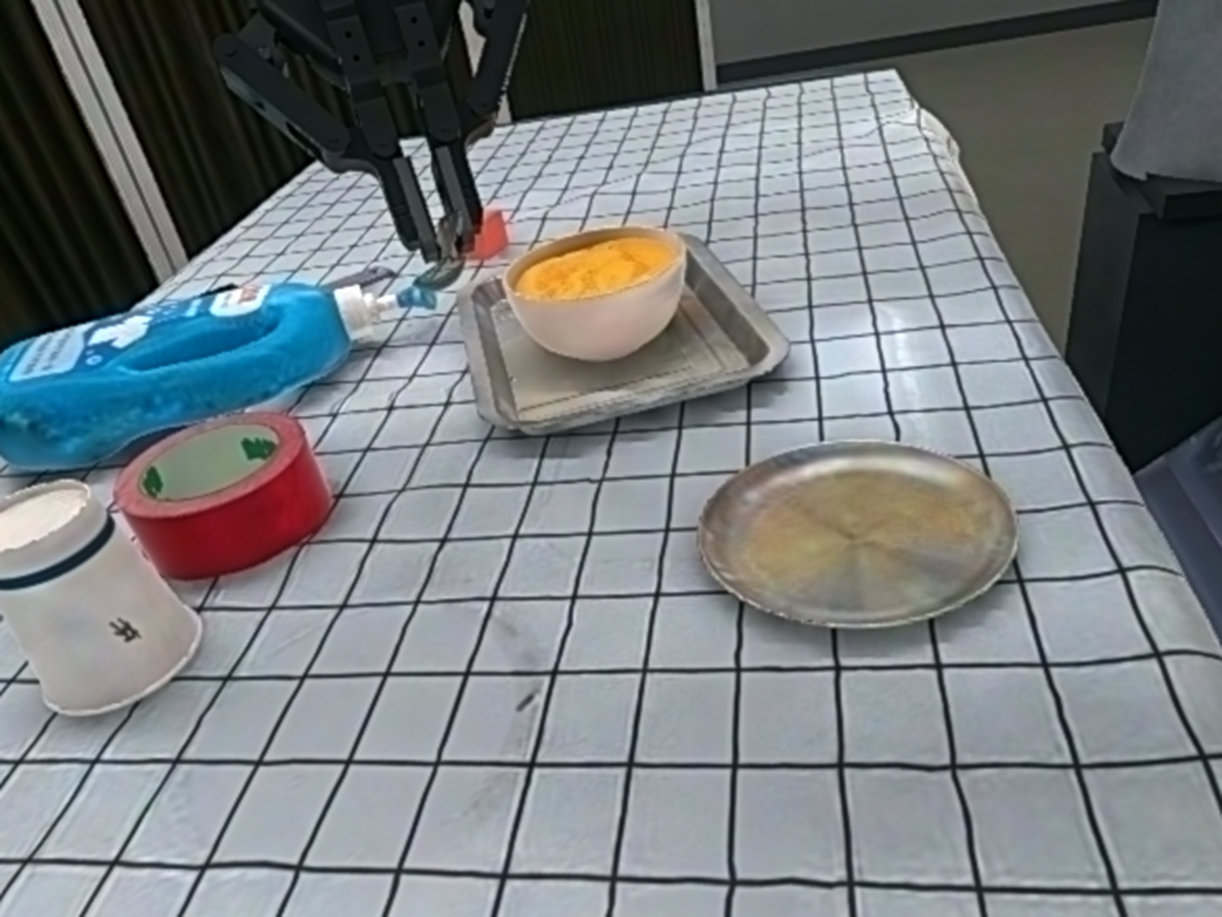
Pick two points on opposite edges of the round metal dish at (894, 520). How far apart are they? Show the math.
Physical span ≈ 13.6 cm
Endpoints: (696, 533), (1018, 533)
Span in pixels = 1018 − 696 = 322 px
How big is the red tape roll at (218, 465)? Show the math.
Physical span ≈ 9.7 cm
Endpoints: (136, 540), (313, 451)
Span in pixels = √((313 − 136)² + (540 − 451)²) = 198 px
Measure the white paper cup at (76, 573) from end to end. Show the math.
Physical span ≈ 10.4 cm
Endpoints: (31, 487), (142, 698)
Span in pixels = √((142 − 31)² + (698 − 487)²) = 238 px
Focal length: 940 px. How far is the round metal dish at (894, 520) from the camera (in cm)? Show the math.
Distance = focal length × physical span / span in pixels = 940 × 13.6 / 322 = 39.7 cm
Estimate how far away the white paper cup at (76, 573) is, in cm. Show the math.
Distance = focal length × physical span / span in pixels = 940 × 10.4 / 238 = 41.1 cm
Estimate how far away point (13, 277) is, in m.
1.077
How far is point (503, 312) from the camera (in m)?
0.681
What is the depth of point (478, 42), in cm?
129.4
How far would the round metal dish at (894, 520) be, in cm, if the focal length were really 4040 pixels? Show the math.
Distance = focal length × physical span / span in pixels = 4040 × 13.6 / 322 = 170.6 cm
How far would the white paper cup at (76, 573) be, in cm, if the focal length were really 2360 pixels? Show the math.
Distance = focal length × physical span / span in pixels = 2360 × 10.4 / 238 = 103.1 cm
